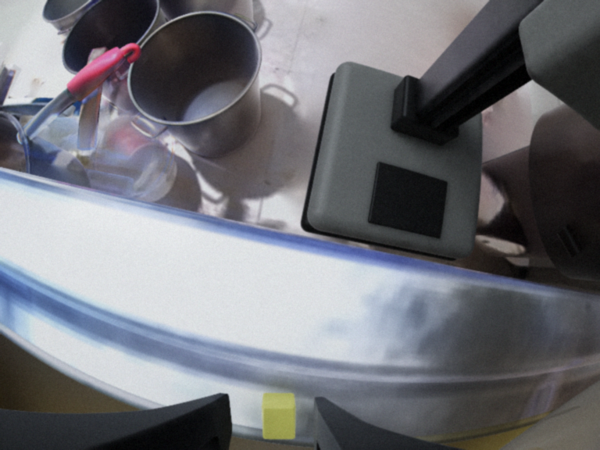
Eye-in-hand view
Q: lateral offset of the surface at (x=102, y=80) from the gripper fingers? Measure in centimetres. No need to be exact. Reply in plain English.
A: Seen from the wrist camera, the surface at (x=102, y=80) is offset from the fingertips by 26cm to the left.
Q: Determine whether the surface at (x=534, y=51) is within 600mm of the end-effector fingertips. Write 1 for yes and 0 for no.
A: 1
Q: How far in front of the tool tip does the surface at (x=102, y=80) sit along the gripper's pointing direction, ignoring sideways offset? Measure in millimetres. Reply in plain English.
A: Only counting the approach direction, the surface at (x=102, y=80) is forward of the fingertip plane by 200mm.
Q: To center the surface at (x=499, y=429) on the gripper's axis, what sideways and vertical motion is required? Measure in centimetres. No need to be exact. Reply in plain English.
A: In the tool frame, pointing the fingers straight at the surface at (x=499, y=429) calls for a shift of 10cm to the right and 4cm down.
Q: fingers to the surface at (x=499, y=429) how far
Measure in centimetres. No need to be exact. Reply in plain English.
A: The distance separating the surface at (x=499, y=429) from the fingertips is 11cm.
